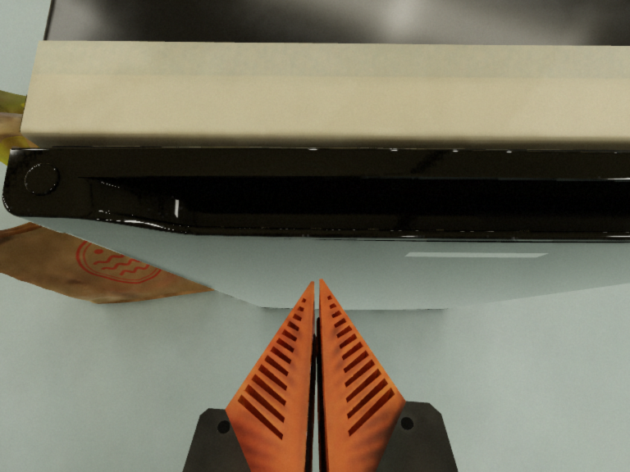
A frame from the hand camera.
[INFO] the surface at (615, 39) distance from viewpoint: 18.8cm
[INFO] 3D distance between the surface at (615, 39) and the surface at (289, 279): 28.2cm
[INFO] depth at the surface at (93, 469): 87.2cm
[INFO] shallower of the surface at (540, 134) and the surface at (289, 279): the surface at (540, 134)
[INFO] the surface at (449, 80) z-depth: 18.2cm
